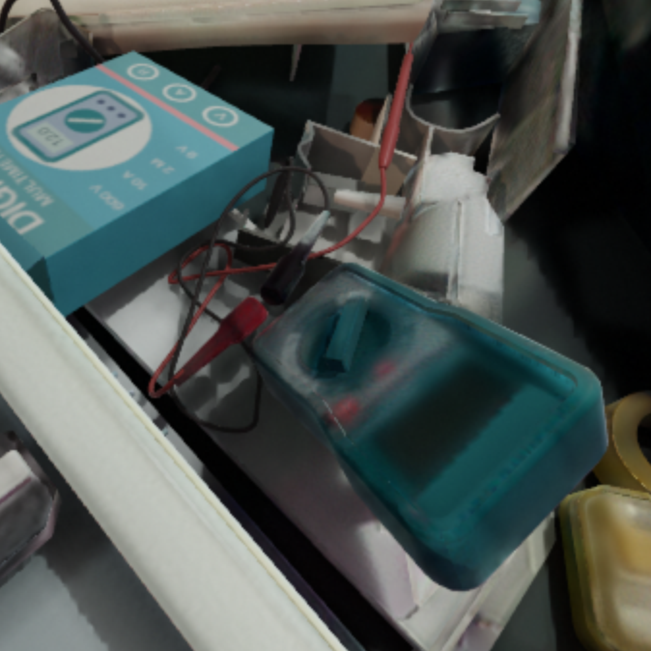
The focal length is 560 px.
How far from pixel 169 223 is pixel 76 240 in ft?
0.173

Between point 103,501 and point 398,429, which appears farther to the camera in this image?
point 398,429

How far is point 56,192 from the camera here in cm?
20.7

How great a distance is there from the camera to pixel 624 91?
0.351m

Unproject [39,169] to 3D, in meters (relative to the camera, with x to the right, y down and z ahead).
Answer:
(-0.121, -0.067, 0.213)

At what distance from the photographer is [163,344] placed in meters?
0.254

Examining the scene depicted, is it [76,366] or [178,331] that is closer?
[76,366]

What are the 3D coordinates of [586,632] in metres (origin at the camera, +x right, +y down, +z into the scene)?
(0.095, 0.120, 0.264)

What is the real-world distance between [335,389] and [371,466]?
0.035 meters

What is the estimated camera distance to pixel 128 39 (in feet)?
0.962

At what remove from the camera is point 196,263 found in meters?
0.279

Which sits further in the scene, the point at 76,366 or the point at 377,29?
the point at 377,29

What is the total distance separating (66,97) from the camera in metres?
0.248

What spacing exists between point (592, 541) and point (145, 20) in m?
0.324

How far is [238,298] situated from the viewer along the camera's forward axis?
0.912 ft

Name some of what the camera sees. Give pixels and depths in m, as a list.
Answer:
- teal multimeter (520,425): 0.165 m

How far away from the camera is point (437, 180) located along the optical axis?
310 millimetres

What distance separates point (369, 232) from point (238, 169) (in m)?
0.096
